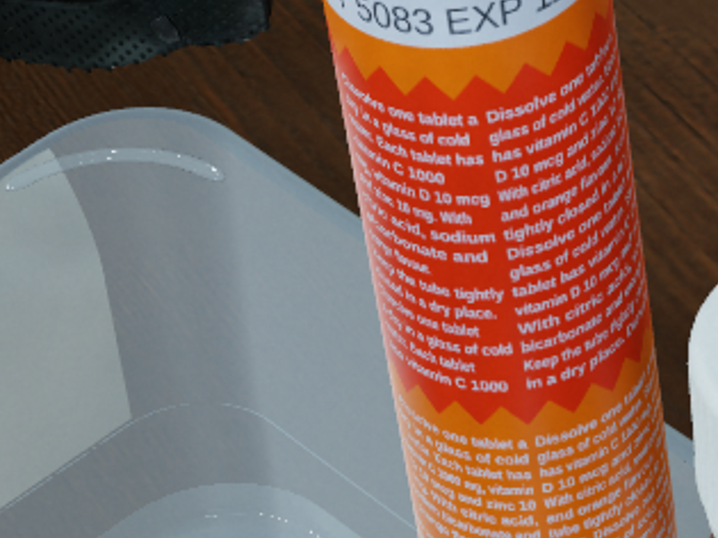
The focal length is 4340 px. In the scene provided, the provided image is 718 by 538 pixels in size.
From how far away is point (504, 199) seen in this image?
418 mm

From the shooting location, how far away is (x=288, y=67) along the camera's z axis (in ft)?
2.495

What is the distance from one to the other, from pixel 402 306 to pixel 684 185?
0.294 metres

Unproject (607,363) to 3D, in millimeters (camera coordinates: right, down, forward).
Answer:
(25, 10, 438)

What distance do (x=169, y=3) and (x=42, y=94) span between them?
0.239 metres

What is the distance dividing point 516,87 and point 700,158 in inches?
12.65

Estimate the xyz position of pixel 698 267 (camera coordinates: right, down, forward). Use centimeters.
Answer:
(5.5, 0.0, 70.8)

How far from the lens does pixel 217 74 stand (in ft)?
2.499

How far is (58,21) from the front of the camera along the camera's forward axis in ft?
1.763

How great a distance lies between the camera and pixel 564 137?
41.6 cm

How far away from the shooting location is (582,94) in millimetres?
415

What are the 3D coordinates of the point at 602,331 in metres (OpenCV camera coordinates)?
(0.024, 0.006, 0.435)

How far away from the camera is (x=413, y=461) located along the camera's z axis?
452mm

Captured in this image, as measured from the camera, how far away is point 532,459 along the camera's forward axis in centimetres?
44.2

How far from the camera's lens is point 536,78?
1.344ft
